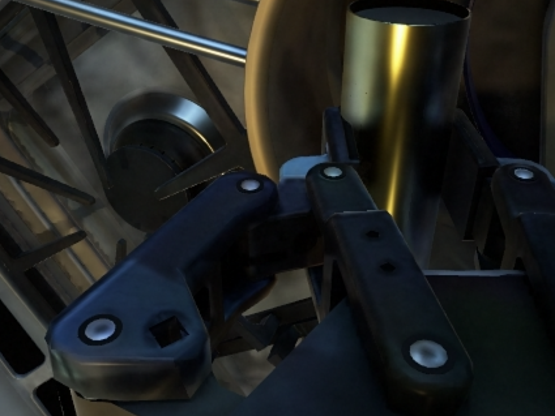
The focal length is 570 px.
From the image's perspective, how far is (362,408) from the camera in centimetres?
7.8

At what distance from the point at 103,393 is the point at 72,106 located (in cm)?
29.5

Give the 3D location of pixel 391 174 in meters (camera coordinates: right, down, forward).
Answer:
(0.030, -0.009, 0.151)

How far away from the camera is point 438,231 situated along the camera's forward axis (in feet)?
0.816

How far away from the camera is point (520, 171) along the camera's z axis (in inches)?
4.95

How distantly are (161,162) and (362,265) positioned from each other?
310 millimetres

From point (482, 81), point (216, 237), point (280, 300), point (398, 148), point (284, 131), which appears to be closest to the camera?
point (216, 237)

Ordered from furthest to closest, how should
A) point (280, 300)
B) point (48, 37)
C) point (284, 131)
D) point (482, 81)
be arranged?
point (280, 300)
point (48, 37)
point (482, 81)
point (284, 131)

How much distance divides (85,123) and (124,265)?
0.275 metres

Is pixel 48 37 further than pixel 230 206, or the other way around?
pixel 48 37

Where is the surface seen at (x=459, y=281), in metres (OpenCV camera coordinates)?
(0.032, 0.013, 0.101)

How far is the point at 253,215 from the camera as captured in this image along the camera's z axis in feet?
0.379

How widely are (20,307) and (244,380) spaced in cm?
21.2

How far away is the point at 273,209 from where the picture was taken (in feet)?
0.398

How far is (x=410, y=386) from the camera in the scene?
73 millimetres

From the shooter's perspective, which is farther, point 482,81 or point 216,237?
point 482,81

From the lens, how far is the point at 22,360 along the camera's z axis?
48.3 cm

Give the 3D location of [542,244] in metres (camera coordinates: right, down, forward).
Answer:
(0.045, 0.006, 0.098)

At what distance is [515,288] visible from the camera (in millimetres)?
99

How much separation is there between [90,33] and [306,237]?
0.329 meters

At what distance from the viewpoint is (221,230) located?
10.8 centimetres

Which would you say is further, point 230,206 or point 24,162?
point 24,162

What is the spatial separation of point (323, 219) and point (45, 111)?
0.410 meters
